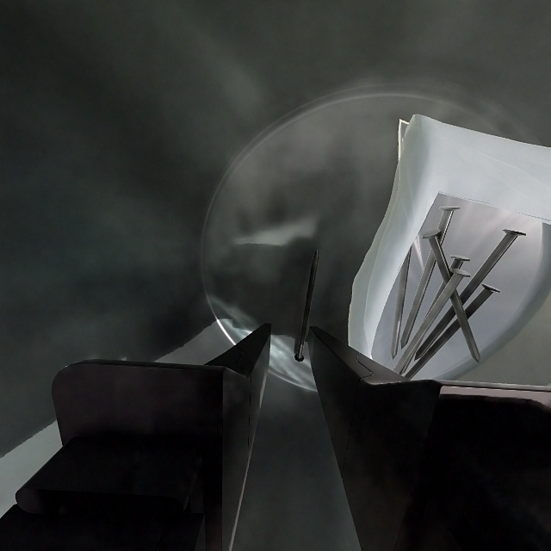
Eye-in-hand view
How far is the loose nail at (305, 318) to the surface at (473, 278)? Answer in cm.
7.9 centimeters.

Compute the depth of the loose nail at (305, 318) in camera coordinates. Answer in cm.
11.0 centimeters.

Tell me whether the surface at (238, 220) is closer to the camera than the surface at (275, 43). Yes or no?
No.

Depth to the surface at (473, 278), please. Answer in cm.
8.3 centimeters.

